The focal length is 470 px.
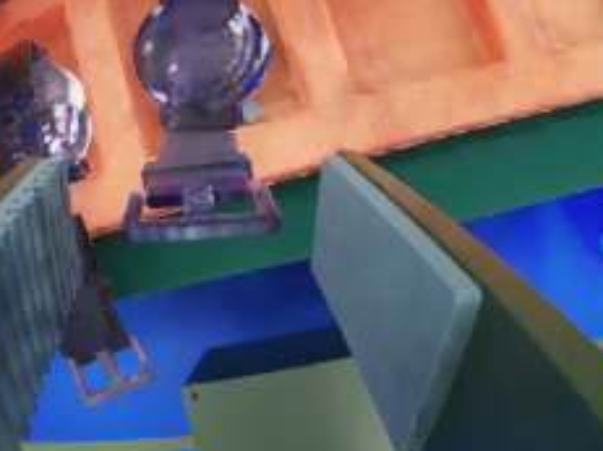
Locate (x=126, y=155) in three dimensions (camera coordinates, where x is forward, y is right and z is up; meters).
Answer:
(0.140, -0.055, 0.023)

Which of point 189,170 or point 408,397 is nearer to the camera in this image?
point 408,397

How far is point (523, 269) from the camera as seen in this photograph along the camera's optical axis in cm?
94.4

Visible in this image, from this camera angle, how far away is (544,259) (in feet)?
3.094

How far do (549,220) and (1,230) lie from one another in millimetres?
1069

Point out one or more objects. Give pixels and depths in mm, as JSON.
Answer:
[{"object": "black watch", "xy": [186, 71], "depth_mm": 138}]

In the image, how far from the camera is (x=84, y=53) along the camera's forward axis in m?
0.137

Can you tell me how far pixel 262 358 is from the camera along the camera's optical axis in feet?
2.511

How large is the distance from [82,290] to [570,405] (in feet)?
0.453

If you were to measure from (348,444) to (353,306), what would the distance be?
2.378 ft

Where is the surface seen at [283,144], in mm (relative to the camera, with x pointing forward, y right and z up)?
(140, -5, 24)

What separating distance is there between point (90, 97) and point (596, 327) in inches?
45.87

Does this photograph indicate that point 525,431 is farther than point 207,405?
No

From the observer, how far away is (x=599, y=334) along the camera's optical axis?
95.6 centimetres

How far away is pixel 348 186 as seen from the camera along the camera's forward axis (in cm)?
6.9

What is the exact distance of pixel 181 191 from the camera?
0.088 meters

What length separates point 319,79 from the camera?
0.139 m

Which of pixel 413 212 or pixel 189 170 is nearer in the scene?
pixel 413 212
